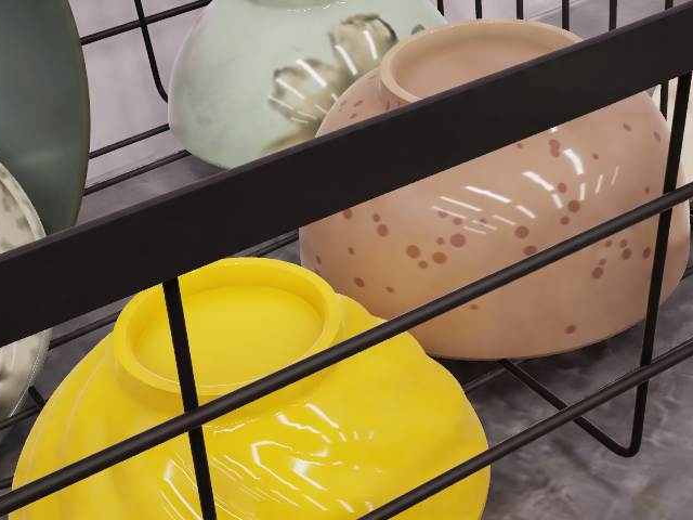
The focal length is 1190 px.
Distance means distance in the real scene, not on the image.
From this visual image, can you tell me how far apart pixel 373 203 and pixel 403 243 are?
1.5 cm

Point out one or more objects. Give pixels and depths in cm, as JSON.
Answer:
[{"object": "black dish rack", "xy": [120, 254], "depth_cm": 18.3}]

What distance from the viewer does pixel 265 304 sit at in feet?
1.003

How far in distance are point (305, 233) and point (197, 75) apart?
0.361ft

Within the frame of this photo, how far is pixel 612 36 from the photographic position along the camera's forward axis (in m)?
0.218

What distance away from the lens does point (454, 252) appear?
0.336 meters

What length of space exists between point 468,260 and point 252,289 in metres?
0.064

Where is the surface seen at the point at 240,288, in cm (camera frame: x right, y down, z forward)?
(-2.8, 0.8, 31.2)

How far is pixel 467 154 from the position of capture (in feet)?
0.698

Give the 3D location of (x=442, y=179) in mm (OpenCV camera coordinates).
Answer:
(27, -23, 337)

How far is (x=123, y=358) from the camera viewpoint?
0.282 m

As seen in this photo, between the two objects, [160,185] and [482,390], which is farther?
[160,185]

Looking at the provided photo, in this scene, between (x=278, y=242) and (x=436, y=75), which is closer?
(x=436, y=75)

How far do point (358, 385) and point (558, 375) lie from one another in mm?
119

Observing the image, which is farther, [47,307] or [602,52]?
[602,52]

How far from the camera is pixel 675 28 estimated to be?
227 millimetres

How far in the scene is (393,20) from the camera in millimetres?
451

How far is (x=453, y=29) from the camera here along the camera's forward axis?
388mm
